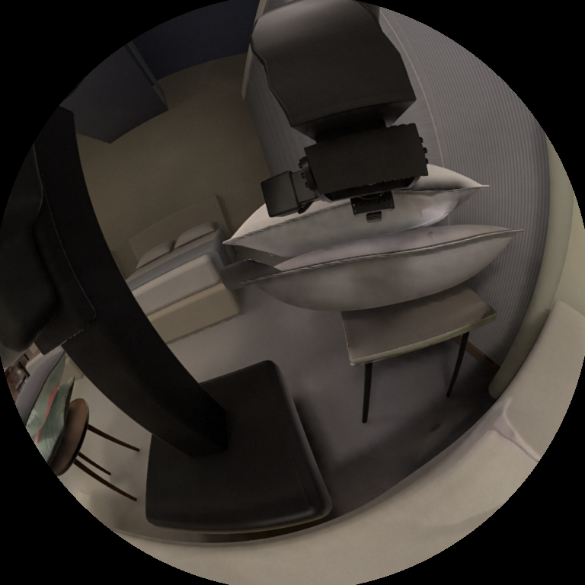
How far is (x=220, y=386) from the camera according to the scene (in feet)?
2.243

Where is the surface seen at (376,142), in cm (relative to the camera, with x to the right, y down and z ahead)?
(6.0, -10.7, 11.0)

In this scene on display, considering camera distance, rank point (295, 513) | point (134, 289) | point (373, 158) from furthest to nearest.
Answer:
point (134, 289)
point (295, 513)
point (373, 158)

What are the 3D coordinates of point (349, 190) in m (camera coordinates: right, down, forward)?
(0.062, -0.111, 0.201)

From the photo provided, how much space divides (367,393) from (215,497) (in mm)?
544

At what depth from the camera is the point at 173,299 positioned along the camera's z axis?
1.445m

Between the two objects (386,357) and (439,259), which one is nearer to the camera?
(439,259)

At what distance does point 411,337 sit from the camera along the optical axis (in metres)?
0.412

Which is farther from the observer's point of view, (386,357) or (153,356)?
(386,357)

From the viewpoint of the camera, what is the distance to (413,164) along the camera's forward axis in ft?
0.363

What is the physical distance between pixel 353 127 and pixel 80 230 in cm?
44.0

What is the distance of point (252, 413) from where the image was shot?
55.8 cm

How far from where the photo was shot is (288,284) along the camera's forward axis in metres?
0.387

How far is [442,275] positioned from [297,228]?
326 millimetres

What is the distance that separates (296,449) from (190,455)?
330mm

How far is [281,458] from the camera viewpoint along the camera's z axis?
411 millimetres

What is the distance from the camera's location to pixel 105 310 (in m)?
0.258
